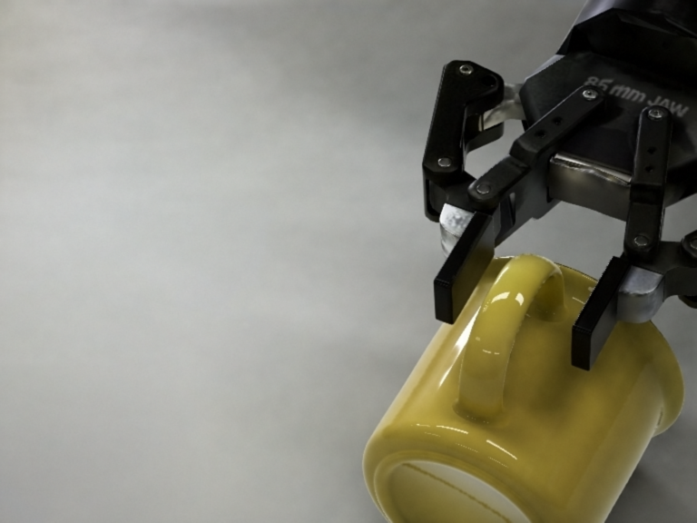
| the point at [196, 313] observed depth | 1.018 meters |
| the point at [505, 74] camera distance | 1.108 meters |
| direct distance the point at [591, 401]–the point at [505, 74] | 0.291 meters |
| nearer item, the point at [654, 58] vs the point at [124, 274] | The point at [654, 58] |
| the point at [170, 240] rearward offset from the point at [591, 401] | 0.203 meters |
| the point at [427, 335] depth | 0.991 meters |
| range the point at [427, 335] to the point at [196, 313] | 0.100 meters |
